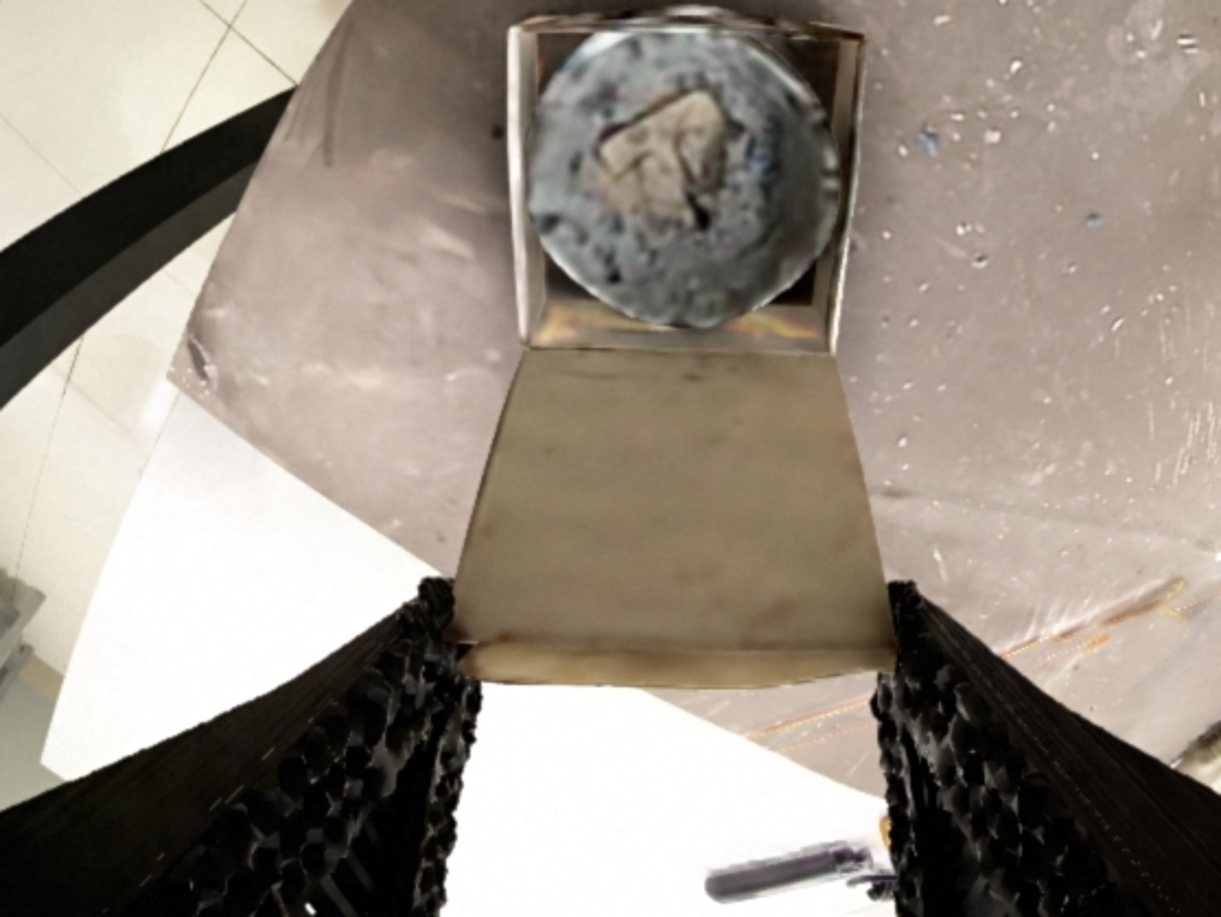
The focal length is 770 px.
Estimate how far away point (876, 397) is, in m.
0.155
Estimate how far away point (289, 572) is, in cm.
18.9
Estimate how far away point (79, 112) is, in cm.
85.3
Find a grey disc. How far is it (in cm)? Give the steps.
Pixel: (629, 156)
Endpoints: (525, 180), (839, 180)
Size in pixels = 839 - 525 = 314 px
Physical size ≈ 5.0 cm
Distance from the camera = focal length · physical size / size in pixels = 770 · 5.0 / 314 = 12.3 cm
